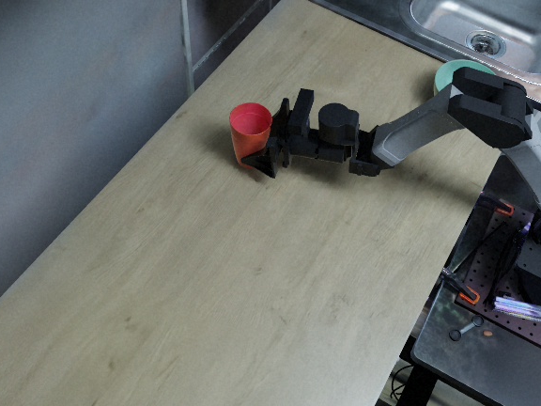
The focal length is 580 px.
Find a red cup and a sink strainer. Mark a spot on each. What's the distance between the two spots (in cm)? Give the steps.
Red cup: pixel (257, 118), depth ≈ 115.7 cm
Sink strainer: pixel (486, 45), depth ≈ 167.0 cm
Difference across the image ≈ 70.3 cm
Depth difference = 167.0 - 115.7 = 51.3 cm
Total distance = √(difference across the image² + depth difference²) = √(70.3² + 51.3²) = 87.0 cm
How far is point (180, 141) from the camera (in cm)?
123.1
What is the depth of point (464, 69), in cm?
92.0
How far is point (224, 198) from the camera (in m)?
1.164
